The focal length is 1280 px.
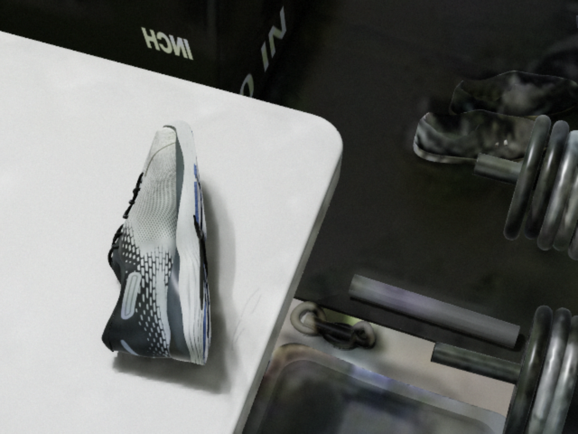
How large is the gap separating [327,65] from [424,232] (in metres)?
0.480

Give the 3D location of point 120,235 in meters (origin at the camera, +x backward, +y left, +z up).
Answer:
(-1.343, 0.176, -0.019)

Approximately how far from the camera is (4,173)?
1466 millimetres

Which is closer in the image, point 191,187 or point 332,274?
point 191,187

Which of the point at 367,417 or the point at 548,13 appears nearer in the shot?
the point at 367,417

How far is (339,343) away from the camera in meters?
2.350

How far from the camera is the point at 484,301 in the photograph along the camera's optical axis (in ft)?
7.973

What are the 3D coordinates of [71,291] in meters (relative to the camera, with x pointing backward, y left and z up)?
(-1.373, 0.232, -0.080)

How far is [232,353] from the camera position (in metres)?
1.337

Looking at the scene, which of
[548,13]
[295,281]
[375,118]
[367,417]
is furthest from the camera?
[548,13]

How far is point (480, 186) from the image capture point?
2599 millimetres

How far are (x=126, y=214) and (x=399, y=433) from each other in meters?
0.772

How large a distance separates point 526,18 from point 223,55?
86.7 cm

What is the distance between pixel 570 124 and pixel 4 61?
4.861 feet

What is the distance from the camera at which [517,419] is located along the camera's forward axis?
1332mm

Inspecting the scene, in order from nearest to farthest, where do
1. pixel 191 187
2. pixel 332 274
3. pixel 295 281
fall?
pixel 191 187 → pixel 295 281 → pixel 332 274

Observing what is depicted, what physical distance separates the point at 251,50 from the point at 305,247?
1.175 meters

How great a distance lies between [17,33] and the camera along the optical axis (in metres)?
2.473

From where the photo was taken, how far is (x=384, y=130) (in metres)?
2.677

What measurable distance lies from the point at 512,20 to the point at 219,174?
62.25 inches

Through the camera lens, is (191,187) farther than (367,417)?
No

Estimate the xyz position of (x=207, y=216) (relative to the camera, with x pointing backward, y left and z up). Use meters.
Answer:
(-1.443, 0.092, 0.001)

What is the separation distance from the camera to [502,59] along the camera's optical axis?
2.820 metres
